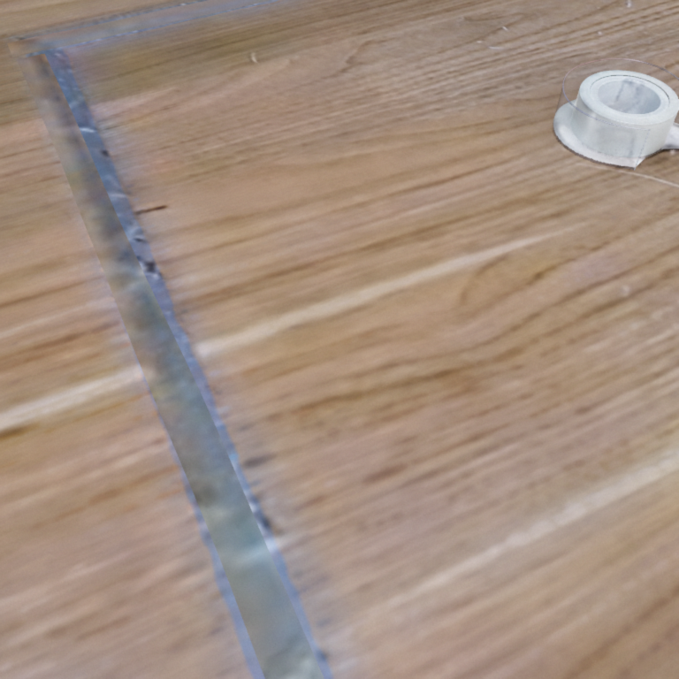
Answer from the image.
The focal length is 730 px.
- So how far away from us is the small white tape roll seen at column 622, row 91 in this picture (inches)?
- Its depth is about 13.6 inches.
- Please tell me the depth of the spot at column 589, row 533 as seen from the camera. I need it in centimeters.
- That's 21.8 centimeters.
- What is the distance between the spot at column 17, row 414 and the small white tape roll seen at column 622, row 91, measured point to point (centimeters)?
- About 29.9 centimeters, straight-line.
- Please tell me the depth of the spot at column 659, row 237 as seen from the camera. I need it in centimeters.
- Depth: 30.1 centimeters.
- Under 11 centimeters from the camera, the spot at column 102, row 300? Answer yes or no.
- No
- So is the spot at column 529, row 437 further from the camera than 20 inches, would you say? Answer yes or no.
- No
